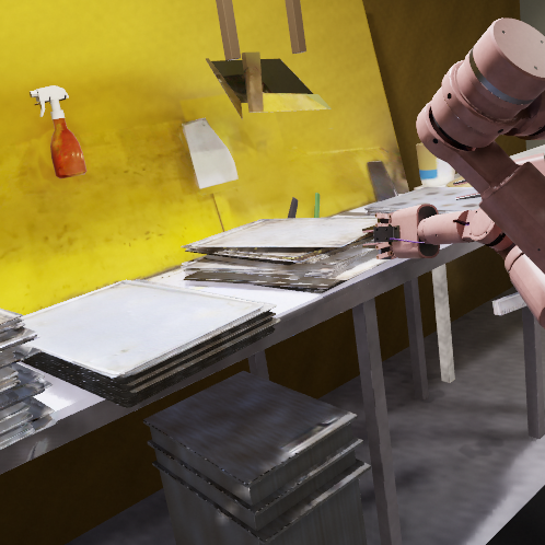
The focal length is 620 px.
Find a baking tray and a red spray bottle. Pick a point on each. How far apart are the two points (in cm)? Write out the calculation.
Baking tray: pixel (340, 227), depth ~ 152.6 cm
Red spray bottle: pixel (72, 152), depth ~ 146.8 cm
Gap in the image plane ~ 66.8 cm
Depth gap = 152.6 - 146.8 = 5.8 cm
Distance = sqrt(gap in the image plane**2 + depth gap**2) = sqrt(66.8**2 + 5.8**2) = 67.1 cm
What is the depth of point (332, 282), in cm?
129.6
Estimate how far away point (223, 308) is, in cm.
113.2
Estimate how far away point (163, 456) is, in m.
1.51
